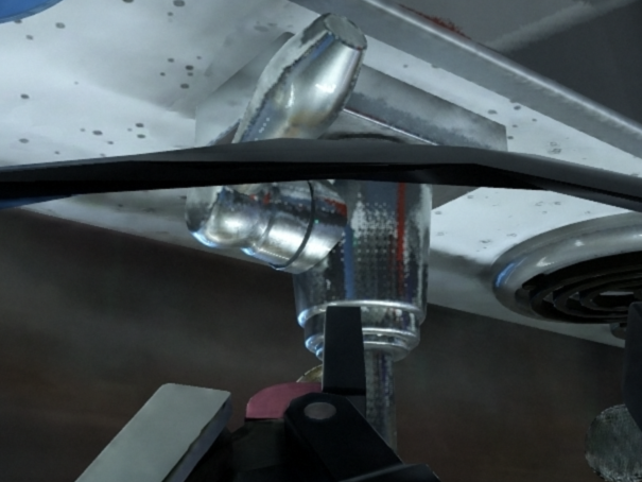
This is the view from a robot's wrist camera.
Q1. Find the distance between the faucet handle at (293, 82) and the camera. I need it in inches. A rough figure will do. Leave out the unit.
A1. 8

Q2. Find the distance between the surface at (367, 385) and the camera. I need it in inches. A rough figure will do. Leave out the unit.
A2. 9

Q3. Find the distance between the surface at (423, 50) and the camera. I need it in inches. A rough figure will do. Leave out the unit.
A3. 9

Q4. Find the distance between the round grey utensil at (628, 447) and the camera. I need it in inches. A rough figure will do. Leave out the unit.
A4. 17

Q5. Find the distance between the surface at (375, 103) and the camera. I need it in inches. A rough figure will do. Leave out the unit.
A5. 9

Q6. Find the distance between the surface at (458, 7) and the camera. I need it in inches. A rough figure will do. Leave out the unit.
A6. 9

